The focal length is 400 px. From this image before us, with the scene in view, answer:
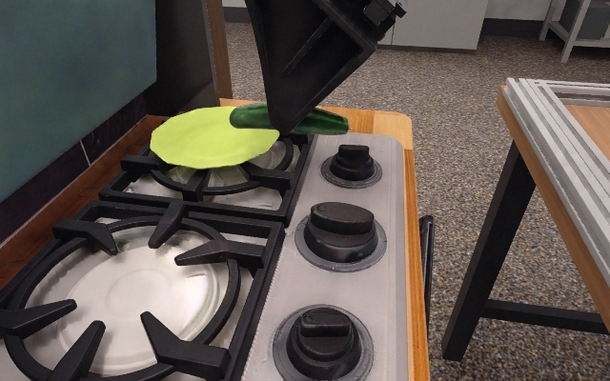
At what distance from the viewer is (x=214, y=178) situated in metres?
0.30

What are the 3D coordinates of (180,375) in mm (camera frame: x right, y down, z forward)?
(-57, 85, 185)

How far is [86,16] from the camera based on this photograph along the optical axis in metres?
0.26

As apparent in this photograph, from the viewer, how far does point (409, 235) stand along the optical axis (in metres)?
0.28

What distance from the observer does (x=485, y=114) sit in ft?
5.32

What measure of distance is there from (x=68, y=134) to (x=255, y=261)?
16.4cm

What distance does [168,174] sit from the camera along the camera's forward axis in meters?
0.32

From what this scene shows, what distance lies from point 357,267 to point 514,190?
383mm

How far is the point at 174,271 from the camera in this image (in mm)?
227

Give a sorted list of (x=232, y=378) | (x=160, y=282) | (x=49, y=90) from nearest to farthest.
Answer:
(x=232, y=378) < (x=160, y=282) < (x=49, y=90)

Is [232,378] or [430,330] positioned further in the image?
[430,330]

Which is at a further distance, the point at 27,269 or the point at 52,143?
the point at 52,143

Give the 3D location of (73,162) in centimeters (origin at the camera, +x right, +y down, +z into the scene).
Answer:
(-18.8, -2.3, 32.6)

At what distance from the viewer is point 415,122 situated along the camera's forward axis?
1.57 metres

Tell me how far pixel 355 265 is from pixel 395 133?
0.20m

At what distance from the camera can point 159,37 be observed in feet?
1.23

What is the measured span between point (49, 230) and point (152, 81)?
0.532 feet
